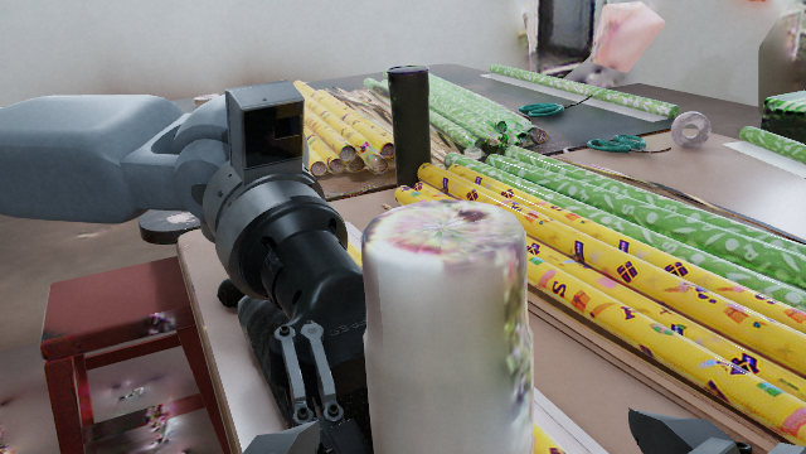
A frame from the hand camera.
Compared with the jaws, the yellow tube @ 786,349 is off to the right.
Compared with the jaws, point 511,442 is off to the right.
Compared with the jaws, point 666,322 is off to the right.
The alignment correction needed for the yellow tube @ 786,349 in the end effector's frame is 10.1in right and 1.4in down.
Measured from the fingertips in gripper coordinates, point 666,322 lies 7.7in right, 1.1in down and 13.6in forward.
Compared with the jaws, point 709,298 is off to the right.
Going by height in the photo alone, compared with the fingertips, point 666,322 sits higher.
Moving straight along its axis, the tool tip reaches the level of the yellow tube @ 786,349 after 10.5in.
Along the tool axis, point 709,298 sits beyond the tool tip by 13.0in.
